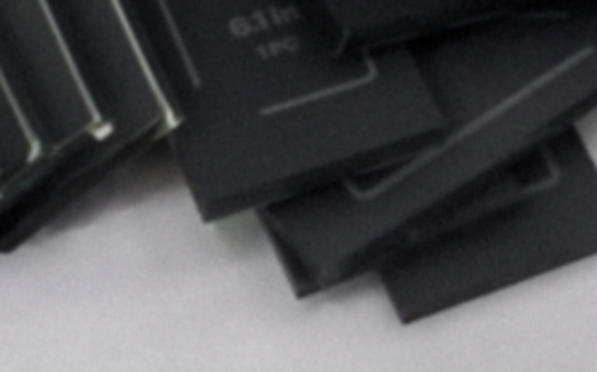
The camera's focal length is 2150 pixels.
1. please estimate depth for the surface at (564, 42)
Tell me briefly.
It's about 0.81 metres away.
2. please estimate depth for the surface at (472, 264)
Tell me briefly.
It's about 0.81 metres away.
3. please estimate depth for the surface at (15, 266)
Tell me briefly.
It's about 0.81 metres away.
